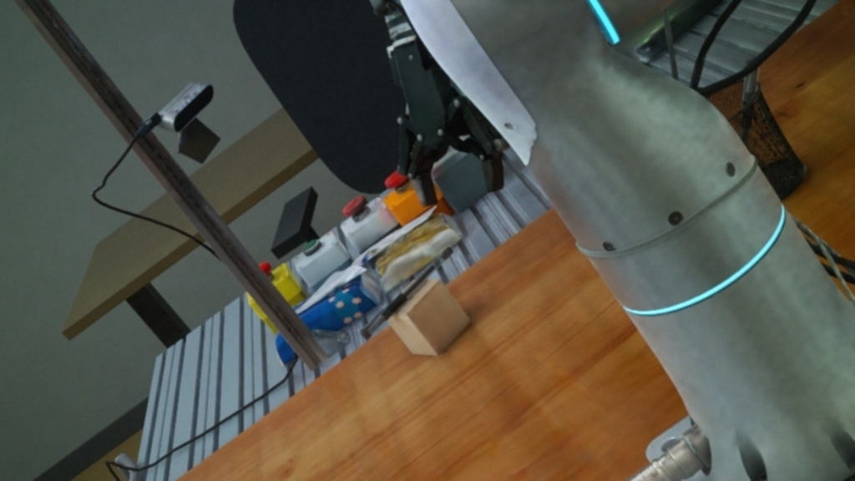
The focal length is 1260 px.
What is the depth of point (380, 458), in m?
1.287
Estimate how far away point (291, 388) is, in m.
1.637
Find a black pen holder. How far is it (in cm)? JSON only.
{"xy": [780, 177], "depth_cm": 124.7}
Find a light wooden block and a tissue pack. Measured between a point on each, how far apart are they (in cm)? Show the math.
Light wooden block: pixel (430, 321), depth ~ 140.1 cm
Tissue pack: pixel (392, 261), depth ~ 167.2 cm
Gap in the image plane ~ 8.0 cm
Depth gap = 167.2 - 140.1 = 27.1 cm
Distance = sqrt(gap in the image plane**2 + depth gap**2) = sqrt(8.0**2 + 27.1**2) = 28.3 cm
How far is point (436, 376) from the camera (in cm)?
136.6
